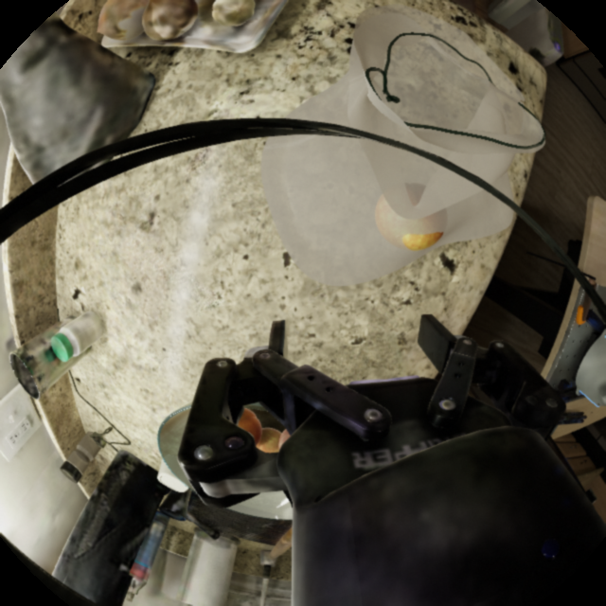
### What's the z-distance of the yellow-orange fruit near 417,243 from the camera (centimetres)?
21.9 centimetres or so.

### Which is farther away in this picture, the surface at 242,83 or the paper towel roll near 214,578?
Looks like the paper towel roll near 214,578.

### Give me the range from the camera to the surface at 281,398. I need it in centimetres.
Around 11.8 centimetres.

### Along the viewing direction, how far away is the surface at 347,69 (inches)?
I'd say 8.1 inches.

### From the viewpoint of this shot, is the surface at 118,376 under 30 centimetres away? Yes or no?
no

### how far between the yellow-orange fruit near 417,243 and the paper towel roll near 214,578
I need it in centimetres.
Roughly 99.1 centimetres.

